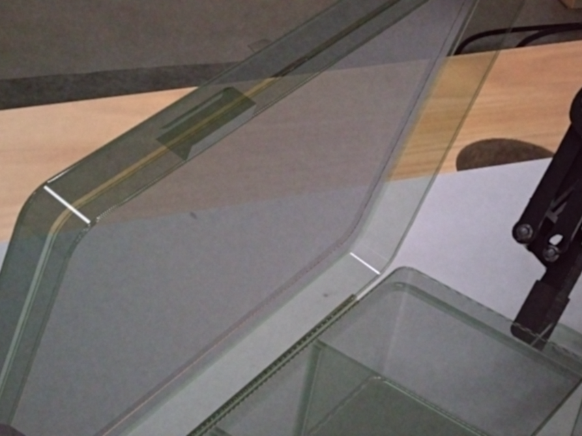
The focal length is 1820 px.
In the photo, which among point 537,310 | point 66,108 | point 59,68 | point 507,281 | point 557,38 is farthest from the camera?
point 557,38

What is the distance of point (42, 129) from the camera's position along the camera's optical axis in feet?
2.195

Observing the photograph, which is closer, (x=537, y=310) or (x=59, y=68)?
(x=537, y=310)

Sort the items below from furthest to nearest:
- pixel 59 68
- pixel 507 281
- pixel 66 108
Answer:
pixel 59 68
pixel 66 108
pixel 507 281

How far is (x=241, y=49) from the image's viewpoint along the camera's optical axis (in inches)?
81.73

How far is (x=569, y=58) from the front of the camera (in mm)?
782

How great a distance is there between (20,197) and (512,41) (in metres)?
1.615

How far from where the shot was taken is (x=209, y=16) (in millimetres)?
2125

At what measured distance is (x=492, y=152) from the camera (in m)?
0.723

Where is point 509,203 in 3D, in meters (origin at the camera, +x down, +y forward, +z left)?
(-0.005, 0.643, -0.077)

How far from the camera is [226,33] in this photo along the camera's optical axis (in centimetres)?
210.0

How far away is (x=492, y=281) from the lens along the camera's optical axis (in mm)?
603

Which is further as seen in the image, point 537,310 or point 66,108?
point 66,108

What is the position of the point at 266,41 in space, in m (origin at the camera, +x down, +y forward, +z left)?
(-0.205, 2.099, 0.028)

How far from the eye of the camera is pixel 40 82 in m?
1.939

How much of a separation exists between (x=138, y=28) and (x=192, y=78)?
0.388ft

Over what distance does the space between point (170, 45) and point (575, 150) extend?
1.547 m

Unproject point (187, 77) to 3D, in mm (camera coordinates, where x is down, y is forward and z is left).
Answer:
(-155, 1999, 113)

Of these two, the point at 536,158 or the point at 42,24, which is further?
the point at 42,24

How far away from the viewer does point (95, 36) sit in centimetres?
204.4

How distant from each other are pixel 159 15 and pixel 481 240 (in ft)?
4.991

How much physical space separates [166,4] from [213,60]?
12.7 cm
